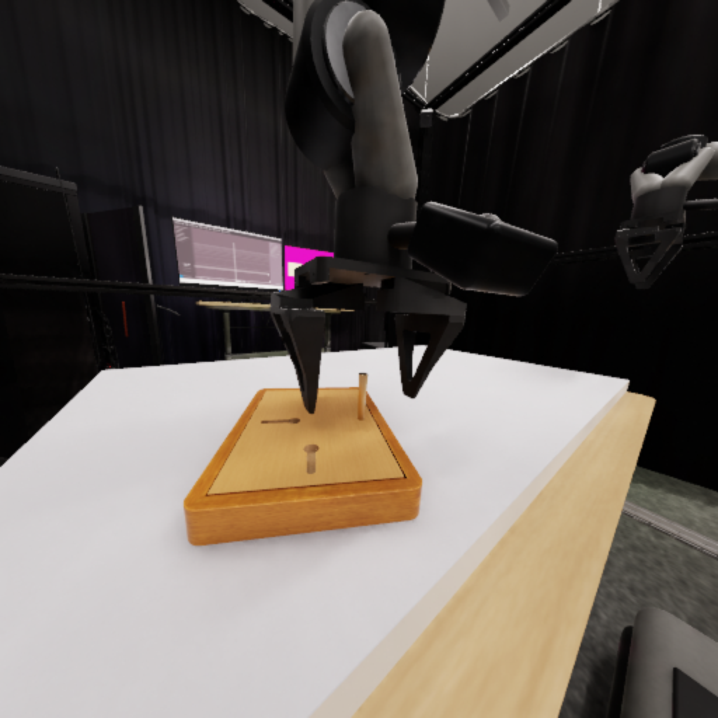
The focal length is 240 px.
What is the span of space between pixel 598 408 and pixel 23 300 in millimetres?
1852

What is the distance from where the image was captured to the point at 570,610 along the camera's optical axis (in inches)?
4.51

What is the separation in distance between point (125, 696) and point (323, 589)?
0.197 ft

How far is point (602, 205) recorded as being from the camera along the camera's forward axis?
3.567ft

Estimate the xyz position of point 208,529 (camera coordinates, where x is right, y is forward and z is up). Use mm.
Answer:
(-69, 111, -78)

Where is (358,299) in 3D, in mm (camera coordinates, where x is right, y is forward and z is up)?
(-1, 193, 48)

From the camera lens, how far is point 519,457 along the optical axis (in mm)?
197

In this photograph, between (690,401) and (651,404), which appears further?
(690,401)

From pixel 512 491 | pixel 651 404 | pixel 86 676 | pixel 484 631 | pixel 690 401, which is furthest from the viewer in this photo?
pixel 690 401

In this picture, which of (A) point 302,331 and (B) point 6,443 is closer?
(A) point 302,331

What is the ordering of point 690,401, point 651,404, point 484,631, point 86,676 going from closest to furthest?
point 86,676 → point 484,631 → point 651,404 → point 690,401

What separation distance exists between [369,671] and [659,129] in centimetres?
178.6

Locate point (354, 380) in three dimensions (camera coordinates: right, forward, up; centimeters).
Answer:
(-0.8, 38.9, -3.5)

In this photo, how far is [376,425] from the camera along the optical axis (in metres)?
0.196

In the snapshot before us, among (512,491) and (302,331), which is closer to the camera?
(302,331)

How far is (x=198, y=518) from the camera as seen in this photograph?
4.31 inches

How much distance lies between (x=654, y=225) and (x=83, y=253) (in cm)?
185.3

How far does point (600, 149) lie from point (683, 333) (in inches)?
33.99

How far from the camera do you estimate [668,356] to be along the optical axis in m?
0.983

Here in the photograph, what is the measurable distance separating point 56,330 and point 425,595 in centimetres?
167.9

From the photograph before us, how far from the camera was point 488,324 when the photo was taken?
59.45 inches

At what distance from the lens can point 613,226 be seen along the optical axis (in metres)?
1.060

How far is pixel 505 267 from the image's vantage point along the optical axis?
0.284ft
